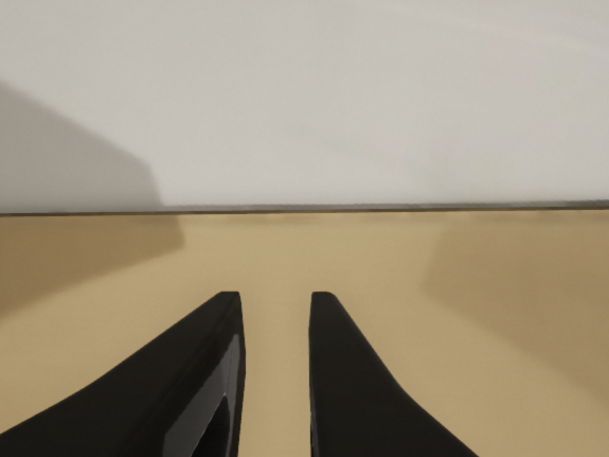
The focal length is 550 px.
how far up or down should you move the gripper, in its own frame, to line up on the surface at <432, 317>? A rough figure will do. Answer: Down 2cm
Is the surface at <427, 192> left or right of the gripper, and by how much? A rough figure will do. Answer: Right 3cm
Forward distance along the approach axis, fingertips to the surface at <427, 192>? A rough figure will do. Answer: 3cm
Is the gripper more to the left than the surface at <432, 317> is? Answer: Yes
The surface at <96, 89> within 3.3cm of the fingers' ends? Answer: No
